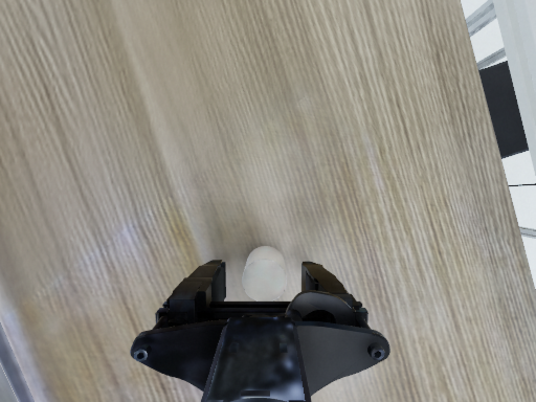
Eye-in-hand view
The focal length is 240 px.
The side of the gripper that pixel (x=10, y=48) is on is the left.
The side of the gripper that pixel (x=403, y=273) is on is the right.
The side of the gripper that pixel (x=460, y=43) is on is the right.
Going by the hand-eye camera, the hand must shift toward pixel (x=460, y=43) up.
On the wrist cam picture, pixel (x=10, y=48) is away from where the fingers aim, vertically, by 15.9 centimetres up.
